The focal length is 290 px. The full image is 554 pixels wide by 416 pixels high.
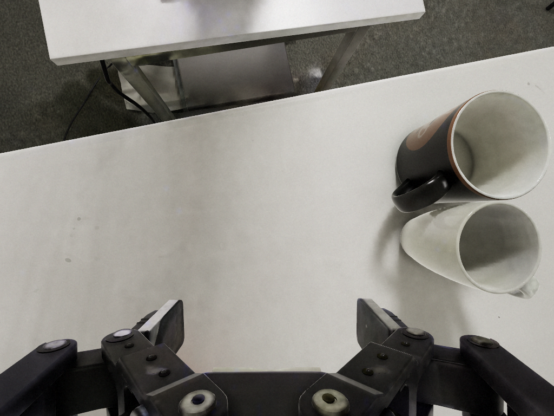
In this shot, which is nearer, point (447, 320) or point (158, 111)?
point (447, 320)

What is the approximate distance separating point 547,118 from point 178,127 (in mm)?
425

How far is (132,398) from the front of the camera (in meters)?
0.076

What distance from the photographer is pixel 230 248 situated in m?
0.301

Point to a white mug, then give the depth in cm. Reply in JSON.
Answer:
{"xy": [440, 239], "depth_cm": 23.5}

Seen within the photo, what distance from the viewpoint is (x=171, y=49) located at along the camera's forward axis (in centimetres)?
46.0

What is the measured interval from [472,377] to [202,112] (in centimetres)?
106.0

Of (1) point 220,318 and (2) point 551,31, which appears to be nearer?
(1) point 220,318

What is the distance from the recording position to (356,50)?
1267 mm

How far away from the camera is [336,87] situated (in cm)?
125.2

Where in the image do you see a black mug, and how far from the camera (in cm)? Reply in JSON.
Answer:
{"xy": [510, 131], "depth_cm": 26.9}

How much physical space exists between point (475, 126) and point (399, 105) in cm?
7.8

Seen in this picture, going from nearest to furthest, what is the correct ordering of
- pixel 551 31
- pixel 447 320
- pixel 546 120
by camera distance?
pixel 447 320 < pixel 546 120 < pixel 551 31

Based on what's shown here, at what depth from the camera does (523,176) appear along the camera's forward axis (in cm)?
25.5

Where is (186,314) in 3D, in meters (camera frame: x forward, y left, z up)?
(0.294, 0.091, -0.108)

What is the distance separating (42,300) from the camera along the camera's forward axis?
0.281 m

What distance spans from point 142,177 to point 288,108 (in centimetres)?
16.8

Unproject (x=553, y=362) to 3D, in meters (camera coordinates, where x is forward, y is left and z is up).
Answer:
(0.334, -0.318, -0.177)

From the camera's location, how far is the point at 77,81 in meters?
1.143
